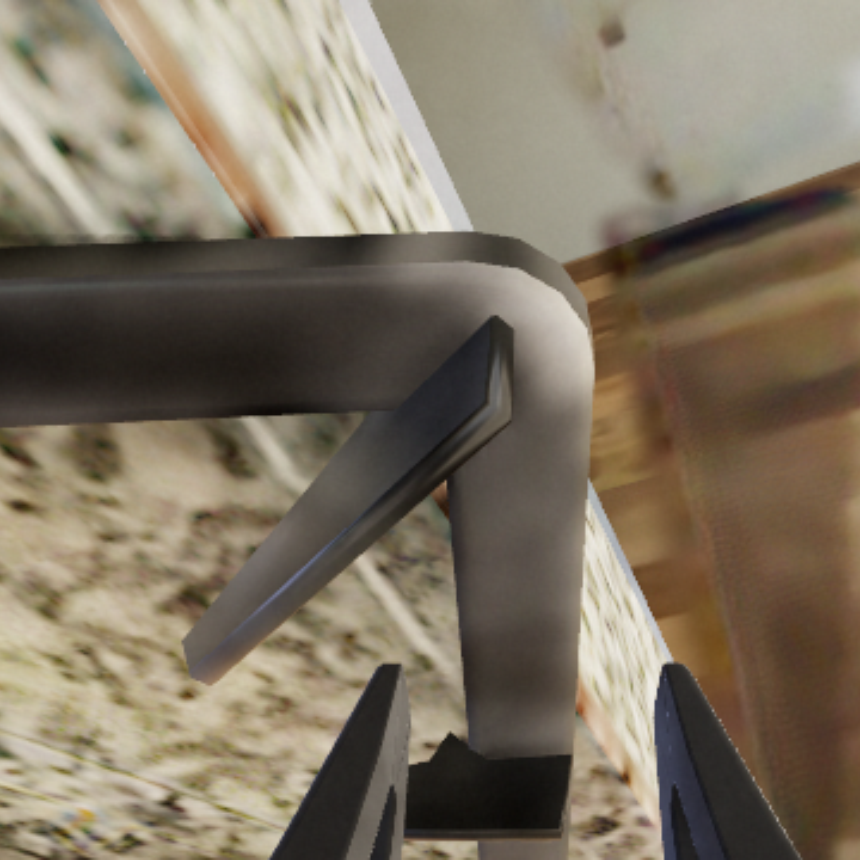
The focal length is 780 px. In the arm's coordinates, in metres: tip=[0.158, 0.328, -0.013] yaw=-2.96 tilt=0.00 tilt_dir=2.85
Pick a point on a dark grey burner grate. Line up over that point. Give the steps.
Dark grey burner grate: at (209, 323)
Where the gripper would land: (532, 652)
Error right in the image: about -0.034 m
Error up in the image: about 0.056 m
Image right, in the arm's axes = (cos(yaw), sin(yaw)) = (cos(-2.96), sin(-2.96)) = (-0.984, -0.181)
Image up, in the arm's axes = (-sin(yaw), cos(yaw)) = (0.181, -0.984)
Move = error right * image right + error up * image up = -0.034 * (-0.984, -0.181) + 0.056 * (0.181, -0.984) = (0.044, -0.049) m
New position = tip + move = (0.158, 0.328) + (0.044, -0.049) = (0.202, 0.279) m
Distance to move = sqrt(0.044^2 + (-0.049)^2) = 0.066 m
Lined up before the move (within 0.02 m)? 0.066 >= 0.02, so no
